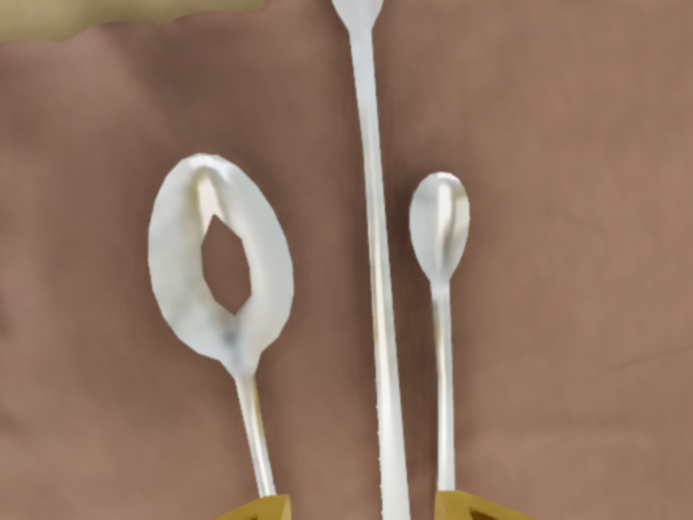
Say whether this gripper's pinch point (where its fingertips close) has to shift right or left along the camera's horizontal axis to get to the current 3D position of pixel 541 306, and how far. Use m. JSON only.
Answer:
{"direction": "right", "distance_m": 0.046}

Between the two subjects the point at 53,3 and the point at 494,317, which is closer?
the point at 53,3

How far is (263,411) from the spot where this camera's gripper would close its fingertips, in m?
0.03

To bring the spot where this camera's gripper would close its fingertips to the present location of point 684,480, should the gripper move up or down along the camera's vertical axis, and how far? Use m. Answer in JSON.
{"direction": "down", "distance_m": 0.019}

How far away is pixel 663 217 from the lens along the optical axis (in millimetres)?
119

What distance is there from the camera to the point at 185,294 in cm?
10.1

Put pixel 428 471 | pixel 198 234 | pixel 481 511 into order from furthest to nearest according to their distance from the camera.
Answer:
pixel 428 471, pixel 198 234, pixel 481 511

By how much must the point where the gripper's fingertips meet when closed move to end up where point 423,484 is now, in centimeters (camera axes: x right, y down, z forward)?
(1.7, 1.2, 3.6)

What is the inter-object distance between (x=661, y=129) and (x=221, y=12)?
0.336 ft

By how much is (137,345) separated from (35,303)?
0.02 metres

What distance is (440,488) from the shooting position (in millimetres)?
117

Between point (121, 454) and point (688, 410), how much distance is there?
5.88 inches

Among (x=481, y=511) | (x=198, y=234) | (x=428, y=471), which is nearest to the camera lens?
(x=481, y=511)

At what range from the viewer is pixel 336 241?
0.11m

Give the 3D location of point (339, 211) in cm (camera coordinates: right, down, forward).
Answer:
(-0.1, -1.1, 10.5)

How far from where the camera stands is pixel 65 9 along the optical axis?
89 mm

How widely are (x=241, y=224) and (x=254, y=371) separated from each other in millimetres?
32

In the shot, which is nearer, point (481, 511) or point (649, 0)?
point (481, 511)

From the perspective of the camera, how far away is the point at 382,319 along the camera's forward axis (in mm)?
105

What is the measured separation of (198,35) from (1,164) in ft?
0.14

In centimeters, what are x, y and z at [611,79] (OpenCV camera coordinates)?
(6.1, -4.1, 10.8)

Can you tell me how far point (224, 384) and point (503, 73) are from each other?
0.09m

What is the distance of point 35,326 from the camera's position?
99 millimetres

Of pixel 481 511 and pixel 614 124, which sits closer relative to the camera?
pixel 481 511

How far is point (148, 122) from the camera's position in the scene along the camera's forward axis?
0.09 metres

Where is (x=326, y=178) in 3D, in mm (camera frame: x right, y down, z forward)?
(-4, -17, 102)

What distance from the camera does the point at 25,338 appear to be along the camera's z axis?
99 mm
